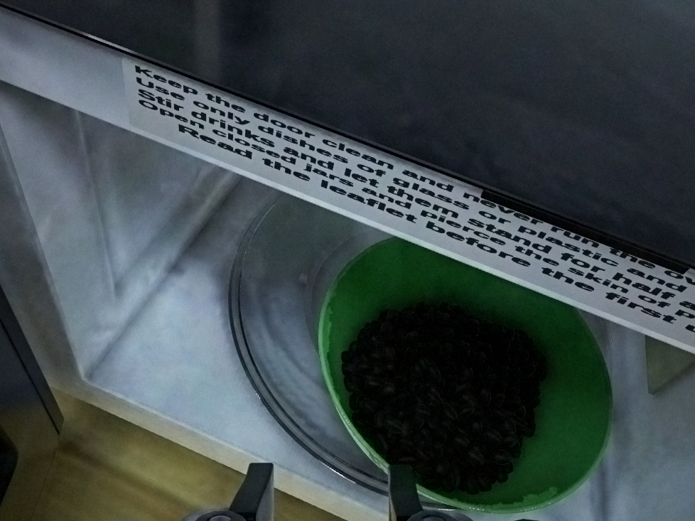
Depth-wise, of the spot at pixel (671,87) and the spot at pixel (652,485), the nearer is the spot at pixel (671,87).
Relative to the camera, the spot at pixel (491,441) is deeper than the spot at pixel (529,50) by 12.4 centimetres.
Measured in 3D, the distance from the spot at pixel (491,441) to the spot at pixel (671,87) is 19.7 centimetres.
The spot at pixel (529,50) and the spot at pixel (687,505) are 22.4 centimetres apart.
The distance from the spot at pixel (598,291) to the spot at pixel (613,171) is 3.1 centimetres.
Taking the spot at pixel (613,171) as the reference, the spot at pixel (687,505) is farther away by 12.2 centimetres.
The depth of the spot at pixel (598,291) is 13.9 centimetres.
